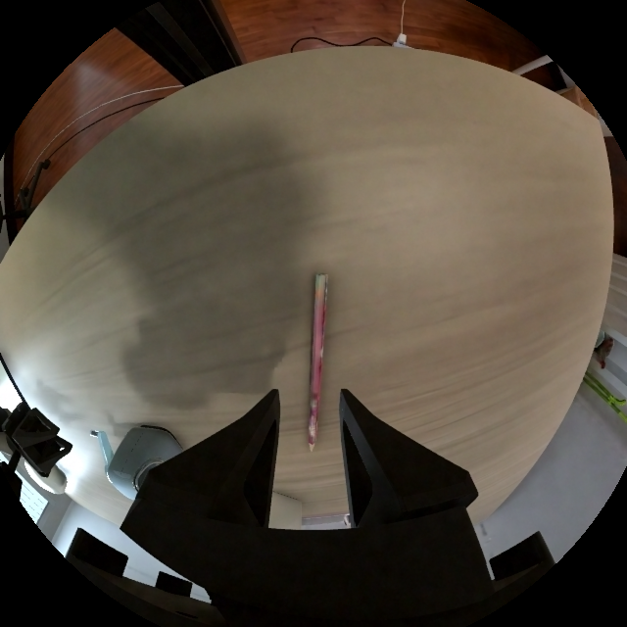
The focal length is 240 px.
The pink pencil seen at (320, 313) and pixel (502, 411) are 11.1 inches apart.
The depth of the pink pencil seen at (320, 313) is 6.4 inches.
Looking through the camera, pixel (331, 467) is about 9.7 inches away.
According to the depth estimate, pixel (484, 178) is 5.1 inches from the camera.
